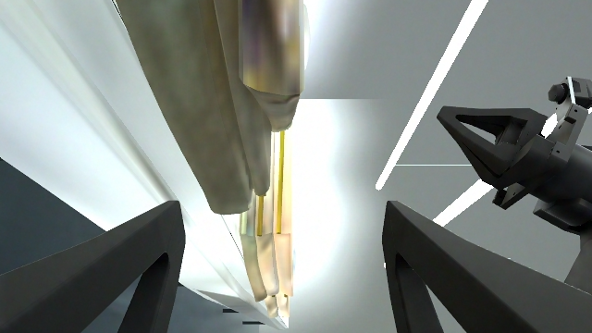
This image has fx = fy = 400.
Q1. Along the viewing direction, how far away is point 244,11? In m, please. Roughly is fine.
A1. 0.18 m.

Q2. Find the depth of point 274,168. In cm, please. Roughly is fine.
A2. 76 cm.

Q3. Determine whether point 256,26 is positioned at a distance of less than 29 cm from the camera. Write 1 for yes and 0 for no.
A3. 1

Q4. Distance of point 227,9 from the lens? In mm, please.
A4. 233 mm.

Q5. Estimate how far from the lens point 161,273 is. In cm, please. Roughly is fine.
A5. 10 cm.

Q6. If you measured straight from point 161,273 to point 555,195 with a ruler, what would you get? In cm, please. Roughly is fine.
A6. 35 cm.

